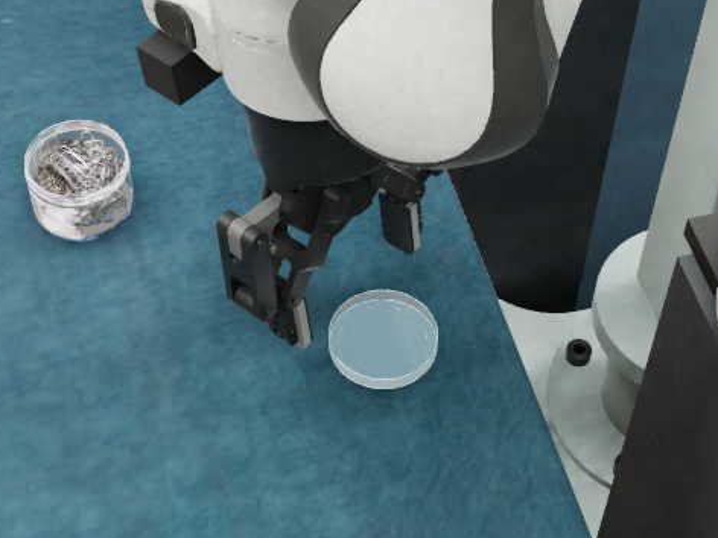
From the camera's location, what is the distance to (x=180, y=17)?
29.18 inches

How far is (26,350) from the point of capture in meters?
0.866

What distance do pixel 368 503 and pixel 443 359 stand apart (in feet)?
0.323

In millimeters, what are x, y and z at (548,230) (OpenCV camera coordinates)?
(179, -37, 1493)

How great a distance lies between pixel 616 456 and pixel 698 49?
1.406 feet

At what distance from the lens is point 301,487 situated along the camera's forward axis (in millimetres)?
817

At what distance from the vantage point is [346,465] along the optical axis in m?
0.825

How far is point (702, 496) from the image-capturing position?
3.118ft

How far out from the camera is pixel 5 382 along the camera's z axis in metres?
0.854

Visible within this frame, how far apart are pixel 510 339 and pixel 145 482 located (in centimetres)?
21.5

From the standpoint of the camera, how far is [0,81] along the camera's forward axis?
38.84 inches

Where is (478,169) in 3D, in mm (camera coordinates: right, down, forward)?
(105, -88, 1392)

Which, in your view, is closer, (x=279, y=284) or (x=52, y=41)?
(x=279, y=284)

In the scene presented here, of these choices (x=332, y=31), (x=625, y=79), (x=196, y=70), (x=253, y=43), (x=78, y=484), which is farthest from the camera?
(x=625, y=79)

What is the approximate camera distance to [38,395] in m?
0.849

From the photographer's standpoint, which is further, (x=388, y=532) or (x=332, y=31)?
(x=388, y=532)

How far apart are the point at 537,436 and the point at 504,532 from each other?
6.0 cm
